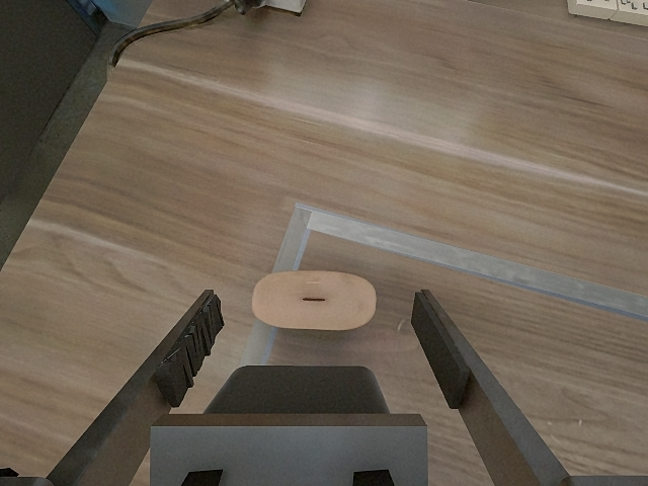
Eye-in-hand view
> the beige rounded block at <316, 290>, width
Use a full sentence.
The physical width of the beige rounded block at <316, 290> comes out to 2.9 cm.
> How long is the beige rounded block at <316, 290> physically? Use a full sentence.
At its longest, the beige rounded block at <316, 290> measures roughly 6.2 cm.
